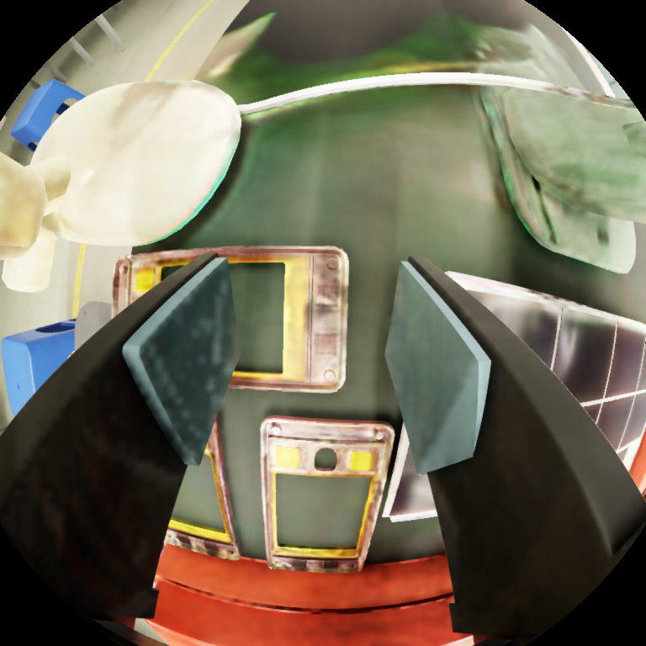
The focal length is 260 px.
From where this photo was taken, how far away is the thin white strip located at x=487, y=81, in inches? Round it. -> Approximately 2 in.
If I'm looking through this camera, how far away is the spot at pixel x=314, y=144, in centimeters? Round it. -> 9 cm, roughly.
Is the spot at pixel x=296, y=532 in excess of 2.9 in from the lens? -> Yes
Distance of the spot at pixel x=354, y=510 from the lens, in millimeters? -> Estimated at 95 mm.
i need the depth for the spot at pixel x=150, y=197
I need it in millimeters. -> Estimated at 70 mm.
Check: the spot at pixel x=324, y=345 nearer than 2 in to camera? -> No
